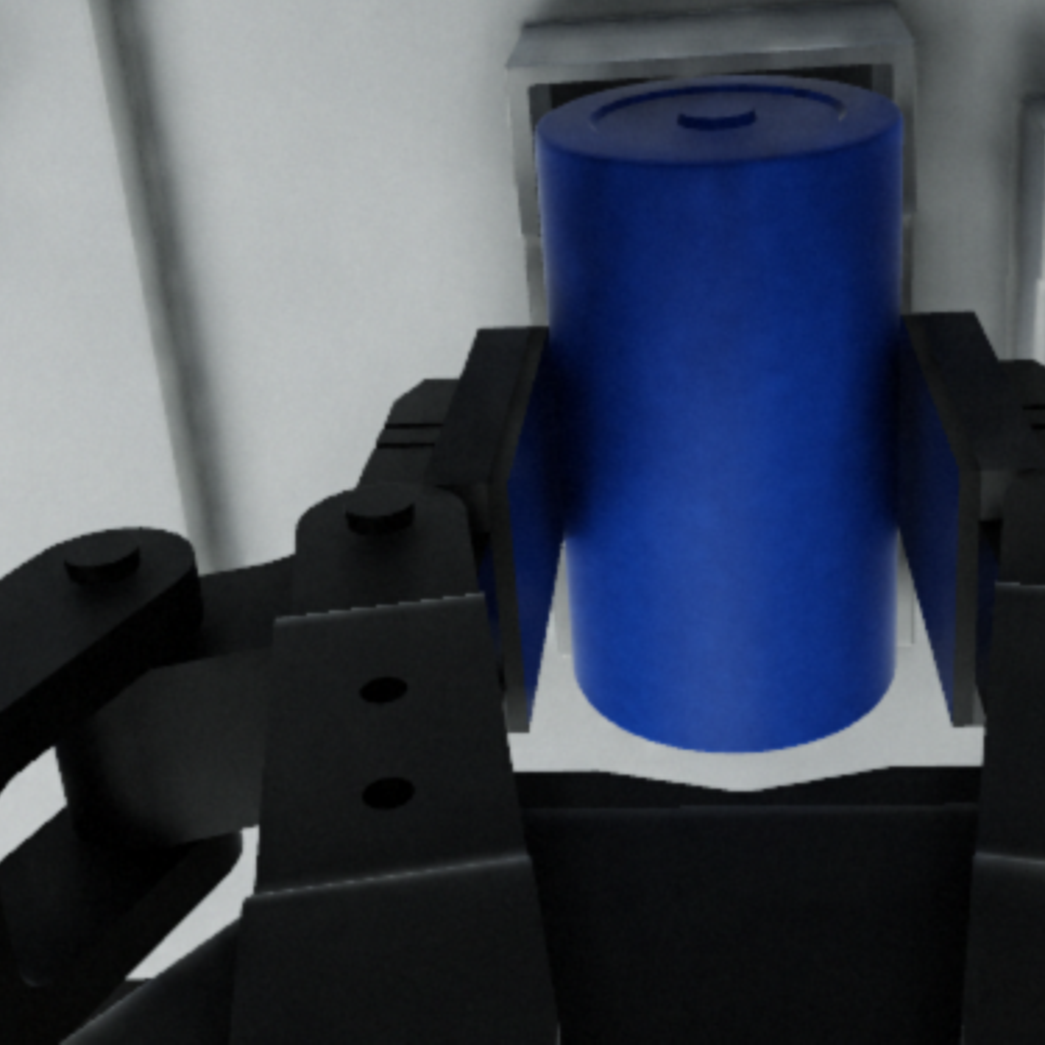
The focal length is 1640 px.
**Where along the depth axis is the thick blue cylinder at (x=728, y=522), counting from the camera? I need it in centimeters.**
Depth: 14 cm.

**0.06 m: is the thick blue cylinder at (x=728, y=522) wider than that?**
no

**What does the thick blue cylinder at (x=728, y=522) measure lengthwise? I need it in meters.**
0.06 m.

